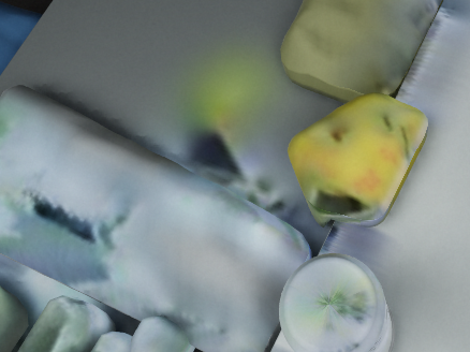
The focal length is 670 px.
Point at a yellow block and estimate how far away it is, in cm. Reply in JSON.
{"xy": [360, 187], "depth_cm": 68.0}
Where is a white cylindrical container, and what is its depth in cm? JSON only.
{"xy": [334, 297], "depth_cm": 53.4}
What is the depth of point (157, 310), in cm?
68.9
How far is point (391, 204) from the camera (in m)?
0.703
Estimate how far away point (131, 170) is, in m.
0.743
